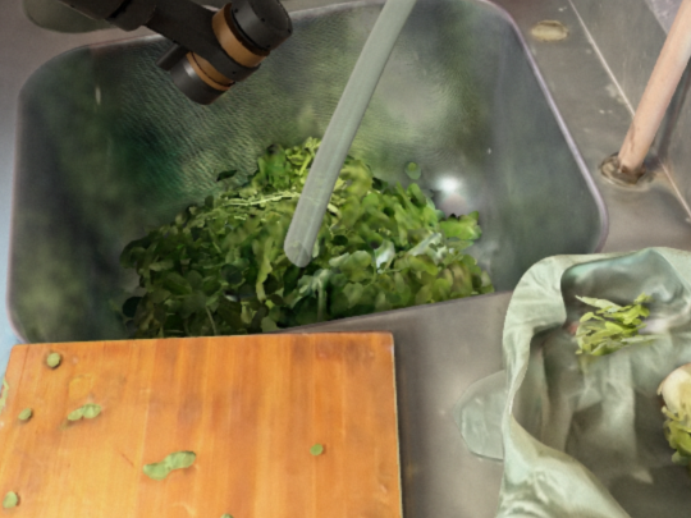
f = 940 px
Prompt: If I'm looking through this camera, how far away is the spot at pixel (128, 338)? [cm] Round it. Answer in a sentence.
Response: The spot at pixel (128, 338) lies at roughly 107 cm from the camera.

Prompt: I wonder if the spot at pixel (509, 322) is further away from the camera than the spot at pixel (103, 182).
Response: No.

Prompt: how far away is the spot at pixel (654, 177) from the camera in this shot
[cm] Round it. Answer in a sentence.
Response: The depth at the spot at pixel (654, 177) is 82 cm.

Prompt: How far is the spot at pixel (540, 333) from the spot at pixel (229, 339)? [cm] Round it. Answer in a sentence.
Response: The distance separating the spot at pixel (540, 333) and the spot at pixel (229, 339) is roughly 23 cm.

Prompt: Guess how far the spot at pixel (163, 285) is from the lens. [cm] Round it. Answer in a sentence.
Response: The spot at pixel (163, 285) appears at a camera distance of 108 cm.

